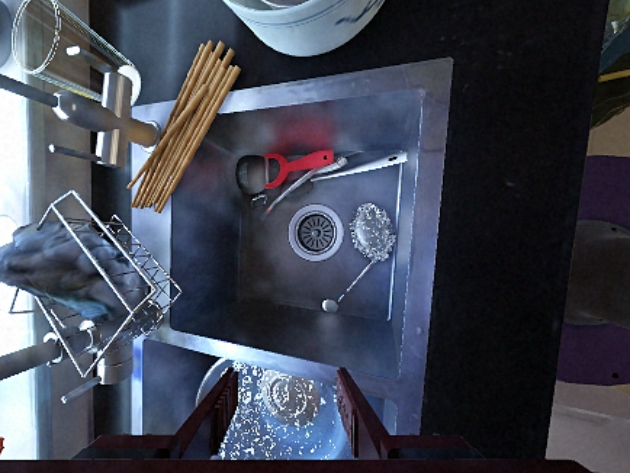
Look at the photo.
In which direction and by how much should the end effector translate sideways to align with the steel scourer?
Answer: right: 5 inches
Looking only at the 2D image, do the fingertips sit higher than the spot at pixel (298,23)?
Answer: no
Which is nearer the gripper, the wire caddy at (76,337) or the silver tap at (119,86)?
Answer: the wire caddy
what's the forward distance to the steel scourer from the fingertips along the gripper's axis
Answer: 10 inches
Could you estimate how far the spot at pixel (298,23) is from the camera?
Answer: 8 inches
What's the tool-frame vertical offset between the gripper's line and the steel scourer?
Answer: up: 6 inches
